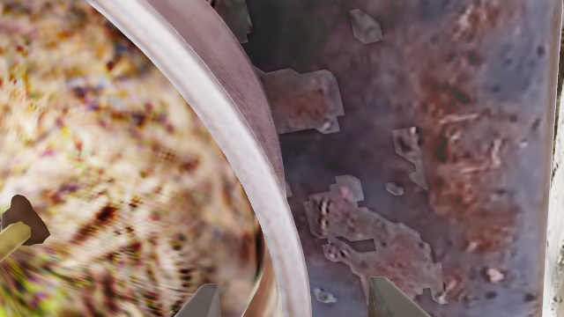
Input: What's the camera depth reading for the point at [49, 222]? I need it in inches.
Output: 5.4
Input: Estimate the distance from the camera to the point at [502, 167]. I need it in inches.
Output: 8.2
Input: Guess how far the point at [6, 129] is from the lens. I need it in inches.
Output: 5.1
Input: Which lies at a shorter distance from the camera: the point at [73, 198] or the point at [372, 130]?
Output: point at [73, 198]
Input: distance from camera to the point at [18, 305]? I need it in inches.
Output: 5.9
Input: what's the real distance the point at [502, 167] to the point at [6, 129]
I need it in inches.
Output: 6.3
